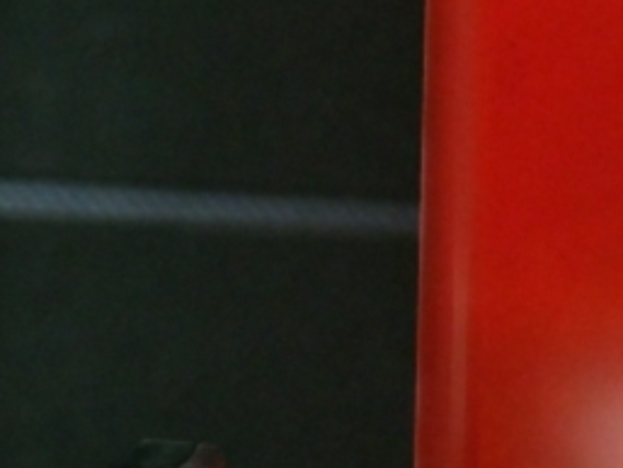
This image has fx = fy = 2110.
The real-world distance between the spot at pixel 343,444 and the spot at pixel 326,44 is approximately 3.8 centimeters.
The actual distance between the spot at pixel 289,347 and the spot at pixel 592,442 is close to 8.4 centimeters.
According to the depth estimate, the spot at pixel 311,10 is 20.1 centimeters from the camera.
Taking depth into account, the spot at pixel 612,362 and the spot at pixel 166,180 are 9.0 centimeters apart.
